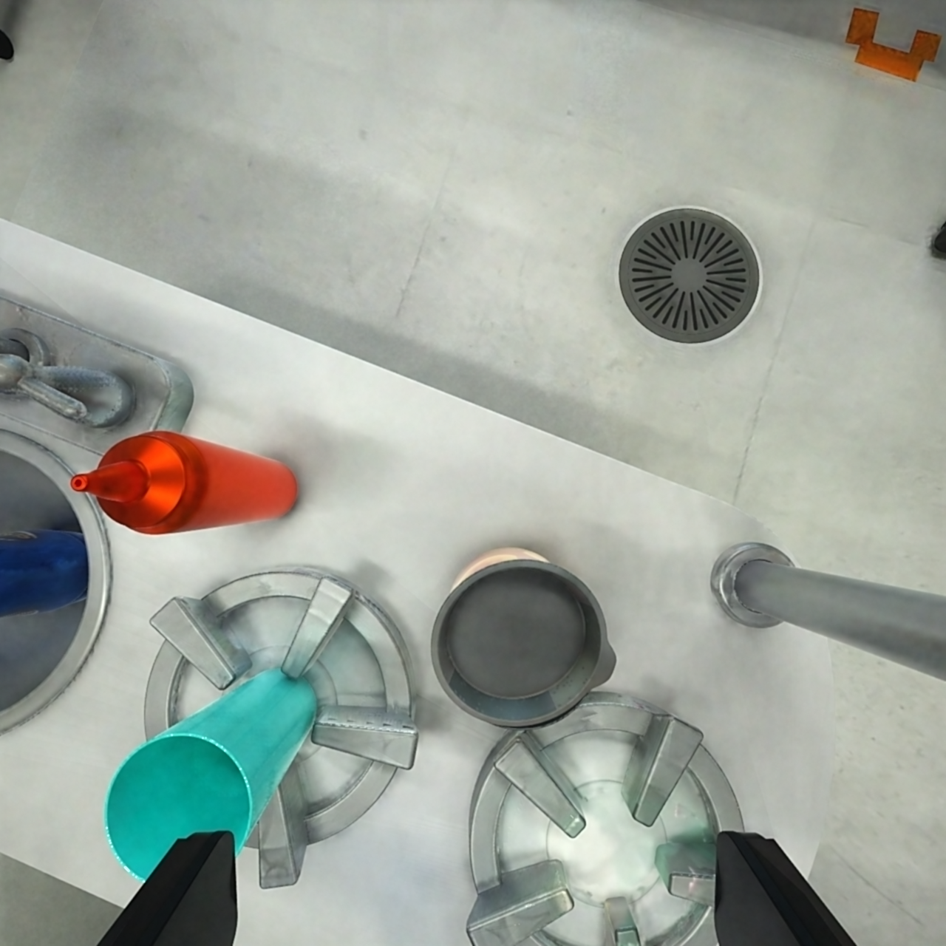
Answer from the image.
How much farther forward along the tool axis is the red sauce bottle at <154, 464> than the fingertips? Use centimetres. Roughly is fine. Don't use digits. Six centimetres.
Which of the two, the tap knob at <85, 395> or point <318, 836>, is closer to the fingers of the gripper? Point <318, 836>.
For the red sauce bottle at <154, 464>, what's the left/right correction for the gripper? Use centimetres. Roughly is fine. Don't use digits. Left ten centimetres.
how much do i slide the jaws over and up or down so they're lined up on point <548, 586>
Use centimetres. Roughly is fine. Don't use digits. Right three centimetres, up two centimetres.
